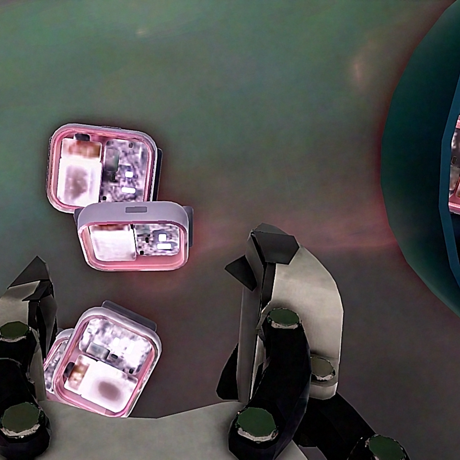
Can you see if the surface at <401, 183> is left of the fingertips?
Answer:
no
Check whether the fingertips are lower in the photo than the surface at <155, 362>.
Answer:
no
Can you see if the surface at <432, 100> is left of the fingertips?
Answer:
no
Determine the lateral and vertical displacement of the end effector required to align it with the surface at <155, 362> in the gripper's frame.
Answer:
right 0.3 cm, down 5.2 cm
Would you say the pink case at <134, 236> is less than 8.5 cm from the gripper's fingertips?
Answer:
yes
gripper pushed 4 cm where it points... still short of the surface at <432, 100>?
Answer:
no
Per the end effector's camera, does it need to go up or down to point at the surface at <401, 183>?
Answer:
up
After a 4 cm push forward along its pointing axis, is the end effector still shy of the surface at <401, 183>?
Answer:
no
